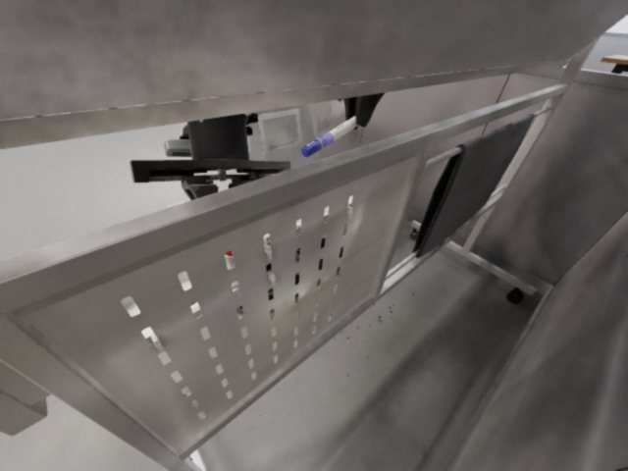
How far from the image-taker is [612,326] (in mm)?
399

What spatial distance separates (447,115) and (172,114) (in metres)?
1.241

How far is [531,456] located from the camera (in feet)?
1.137

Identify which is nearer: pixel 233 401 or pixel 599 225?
pixel 233 401

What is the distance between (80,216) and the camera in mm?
1342

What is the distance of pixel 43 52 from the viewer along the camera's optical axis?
114 millimetres

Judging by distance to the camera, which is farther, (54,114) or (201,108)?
(201,108)

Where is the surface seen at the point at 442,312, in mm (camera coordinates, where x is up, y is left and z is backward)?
(-298, -496, -1023)

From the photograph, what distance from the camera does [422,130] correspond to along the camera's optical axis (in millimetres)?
350

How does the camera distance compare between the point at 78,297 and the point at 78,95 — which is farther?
the point at 78,297

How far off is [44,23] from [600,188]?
4.255 feet

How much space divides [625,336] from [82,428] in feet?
3.693

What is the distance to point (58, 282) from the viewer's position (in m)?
0.147

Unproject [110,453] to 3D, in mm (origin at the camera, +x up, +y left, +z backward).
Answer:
(-536, 500, -650)

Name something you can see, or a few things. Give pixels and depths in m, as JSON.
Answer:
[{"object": "grey cloth", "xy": [448, 200], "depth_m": 0.553}, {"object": "marker", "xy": [343, 130], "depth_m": 0.428}]

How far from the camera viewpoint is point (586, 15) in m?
0.458

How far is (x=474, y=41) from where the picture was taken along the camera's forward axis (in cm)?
32.0

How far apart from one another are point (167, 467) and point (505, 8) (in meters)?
0.688
